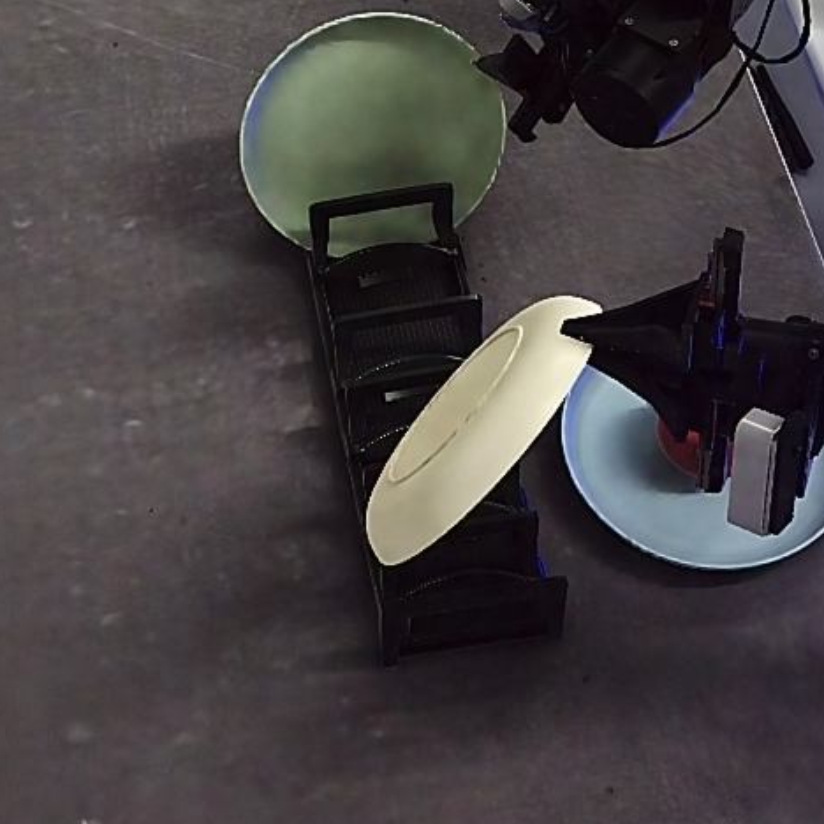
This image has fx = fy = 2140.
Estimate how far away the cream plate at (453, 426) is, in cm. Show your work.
Actual size ≈ 18.8 cm
Edges: (373, 550), (583, 299)
Size in pixels = √((583 - 373)² + (550 - 299)²) = 327 px
Depth = focal length × actual size / size in pixels = 2140 × 18.8 / 327 = 123.0 cm
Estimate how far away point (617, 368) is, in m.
1.18
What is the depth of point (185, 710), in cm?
138.7
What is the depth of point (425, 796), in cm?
133.7
